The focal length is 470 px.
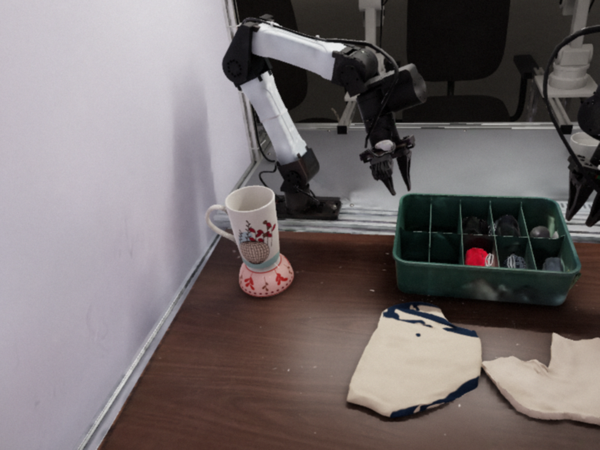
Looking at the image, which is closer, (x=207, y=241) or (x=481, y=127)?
(x=207, y=241)

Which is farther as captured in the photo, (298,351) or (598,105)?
(298,351)

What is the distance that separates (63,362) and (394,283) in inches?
22.97

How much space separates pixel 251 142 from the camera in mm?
1375

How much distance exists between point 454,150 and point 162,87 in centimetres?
81.5

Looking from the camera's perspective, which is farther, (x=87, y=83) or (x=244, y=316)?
(x=244, y=316)

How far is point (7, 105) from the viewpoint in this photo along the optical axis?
0.591 meters

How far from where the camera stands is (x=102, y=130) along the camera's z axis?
0.764 metres

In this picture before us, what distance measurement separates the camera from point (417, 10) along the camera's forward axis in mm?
2223

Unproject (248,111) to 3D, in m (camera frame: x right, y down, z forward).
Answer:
(-0.146, -0.319, 1.309)

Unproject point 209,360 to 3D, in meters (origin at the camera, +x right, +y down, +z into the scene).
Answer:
(-0.154, 0.232, 0.796)

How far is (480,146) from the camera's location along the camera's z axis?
1.320 meters

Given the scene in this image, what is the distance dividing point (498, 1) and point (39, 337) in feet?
7.493

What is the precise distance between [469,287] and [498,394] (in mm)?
198

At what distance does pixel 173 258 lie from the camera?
3.286 ft

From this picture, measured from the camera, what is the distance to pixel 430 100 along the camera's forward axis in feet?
7.786

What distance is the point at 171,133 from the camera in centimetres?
96.6
